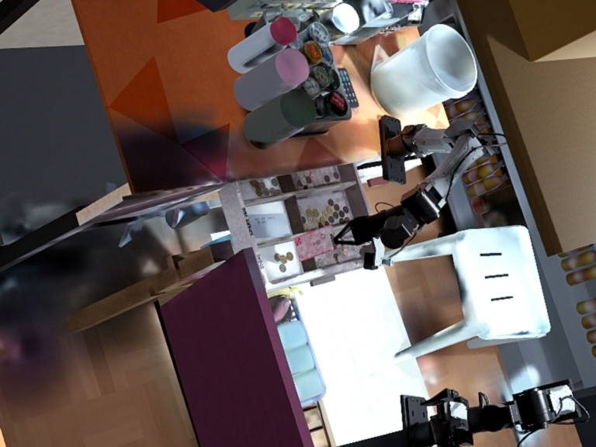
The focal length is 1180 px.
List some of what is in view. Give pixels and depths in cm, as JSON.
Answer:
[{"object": "large white container", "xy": [414, 76], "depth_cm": 322.5}, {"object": "pink banknote", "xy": [305, 243], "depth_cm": 301.6}, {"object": "white plastic stool", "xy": [507, 280], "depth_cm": 413.1}, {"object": "small jar", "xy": [310, 53], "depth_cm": 303.2}]

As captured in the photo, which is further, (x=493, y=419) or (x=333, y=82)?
(x=333, y=82)

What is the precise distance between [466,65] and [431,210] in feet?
2.303

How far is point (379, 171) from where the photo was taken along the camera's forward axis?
3.444 m

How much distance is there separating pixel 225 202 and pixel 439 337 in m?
1.349

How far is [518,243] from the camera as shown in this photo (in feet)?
13.905

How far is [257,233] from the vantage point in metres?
3.052

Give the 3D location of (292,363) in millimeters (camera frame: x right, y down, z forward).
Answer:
(-14, 386, 3252)

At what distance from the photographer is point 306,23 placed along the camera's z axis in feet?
10.355

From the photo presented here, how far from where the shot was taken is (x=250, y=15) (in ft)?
10.003

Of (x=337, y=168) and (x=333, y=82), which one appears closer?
(x=333, y=82)

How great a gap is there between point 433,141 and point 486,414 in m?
0.842

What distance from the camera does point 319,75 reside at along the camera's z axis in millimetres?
3027

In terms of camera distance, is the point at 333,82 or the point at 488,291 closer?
the point at 333,82

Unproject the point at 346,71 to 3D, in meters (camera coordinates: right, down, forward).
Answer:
(0.135, -0.421, 3.276)

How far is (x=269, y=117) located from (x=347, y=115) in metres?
0.301

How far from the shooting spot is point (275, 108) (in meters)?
2.865

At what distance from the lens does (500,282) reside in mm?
4101
